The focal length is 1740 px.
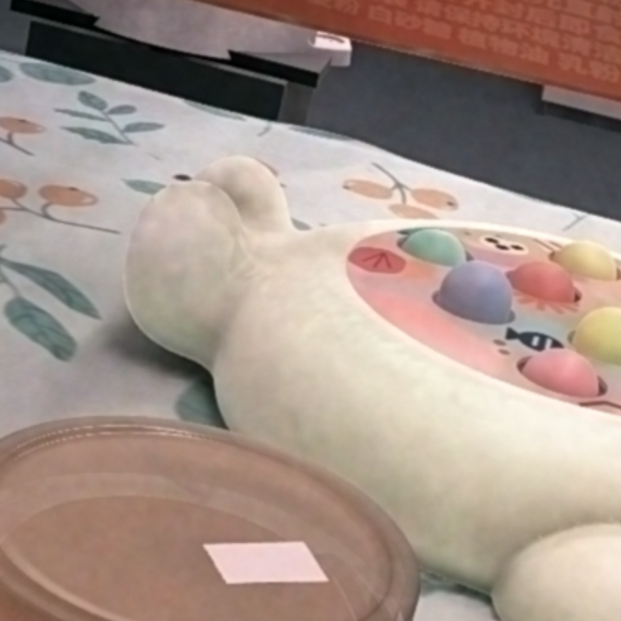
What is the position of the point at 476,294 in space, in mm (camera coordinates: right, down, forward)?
(47, -5, 493)

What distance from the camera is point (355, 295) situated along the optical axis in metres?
0.49

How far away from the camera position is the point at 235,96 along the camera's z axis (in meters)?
0.91

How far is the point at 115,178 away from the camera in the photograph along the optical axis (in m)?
0.69

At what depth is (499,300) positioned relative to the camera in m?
0.49

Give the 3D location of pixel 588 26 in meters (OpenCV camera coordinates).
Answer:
(0.075, -0.077, 0.470)

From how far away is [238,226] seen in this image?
52.6 cm

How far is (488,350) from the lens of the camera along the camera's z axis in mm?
475

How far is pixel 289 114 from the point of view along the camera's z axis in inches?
37.66

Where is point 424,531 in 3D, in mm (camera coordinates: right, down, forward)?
(29, 56, 445)

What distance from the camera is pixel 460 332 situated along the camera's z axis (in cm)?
48.3

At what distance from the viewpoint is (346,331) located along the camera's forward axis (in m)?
0.47
